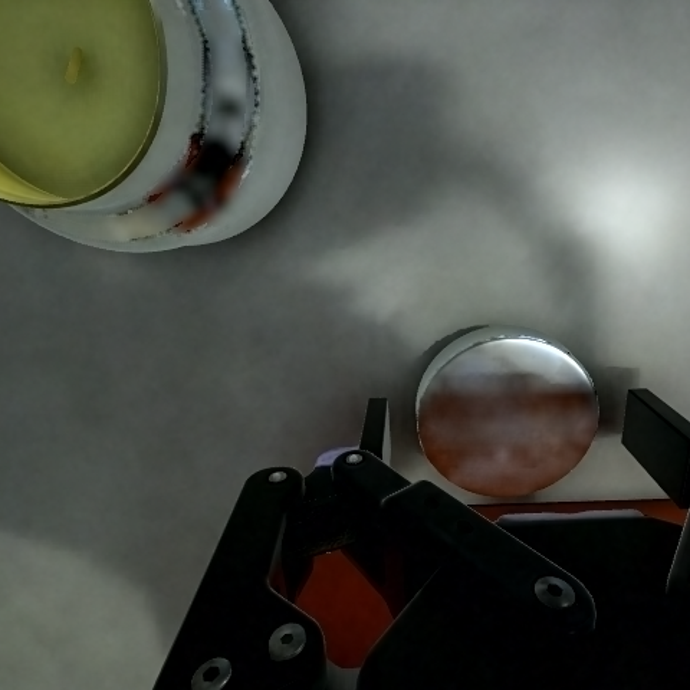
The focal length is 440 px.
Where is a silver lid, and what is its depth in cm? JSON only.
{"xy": [493, 443], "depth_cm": 15.7}
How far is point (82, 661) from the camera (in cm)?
21.5
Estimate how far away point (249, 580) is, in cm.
7.8
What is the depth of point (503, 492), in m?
0.16
